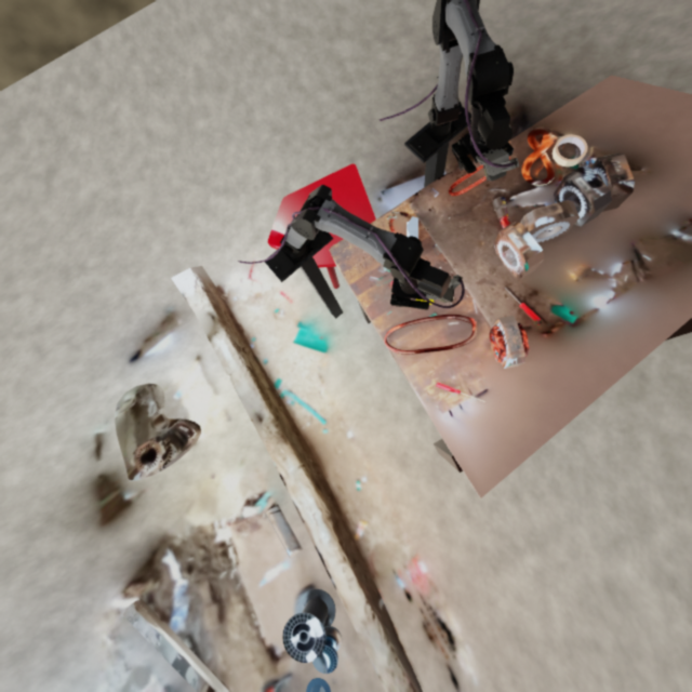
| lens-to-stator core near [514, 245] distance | 1107 millimetres |
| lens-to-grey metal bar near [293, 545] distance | 1843 millimetres |
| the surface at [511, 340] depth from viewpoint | 1071 millimetres |
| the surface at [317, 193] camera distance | 877 millimetres |
